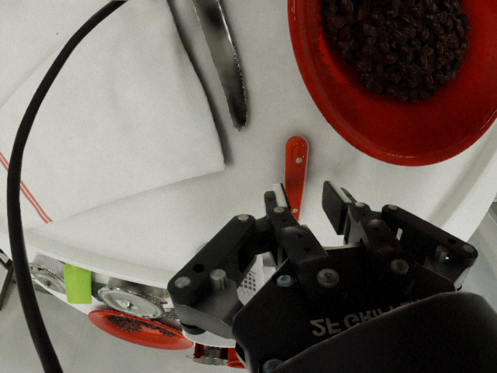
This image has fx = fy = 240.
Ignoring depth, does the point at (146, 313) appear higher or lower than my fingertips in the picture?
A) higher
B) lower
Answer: B
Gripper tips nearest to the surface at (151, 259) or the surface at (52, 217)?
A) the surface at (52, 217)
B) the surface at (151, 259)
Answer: B
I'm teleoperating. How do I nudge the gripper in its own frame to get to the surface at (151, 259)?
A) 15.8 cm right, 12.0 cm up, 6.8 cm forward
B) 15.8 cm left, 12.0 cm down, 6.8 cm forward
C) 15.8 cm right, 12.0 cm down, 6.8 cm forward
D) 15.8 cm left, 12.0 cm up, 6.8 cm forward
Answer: B
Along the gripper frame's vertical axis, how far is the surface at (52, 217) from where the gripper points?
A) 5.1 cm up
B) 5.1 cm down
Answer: B
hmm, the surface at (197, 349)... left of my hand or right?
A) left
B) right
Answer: A
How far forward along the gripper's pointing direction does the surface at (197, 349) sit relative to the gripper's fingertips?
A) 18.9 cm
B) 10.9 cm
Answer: B
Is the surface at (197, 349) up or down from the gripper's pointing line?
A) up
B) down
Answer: B
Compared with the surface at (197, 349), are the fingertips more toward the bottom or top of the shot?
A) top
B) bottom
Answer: A
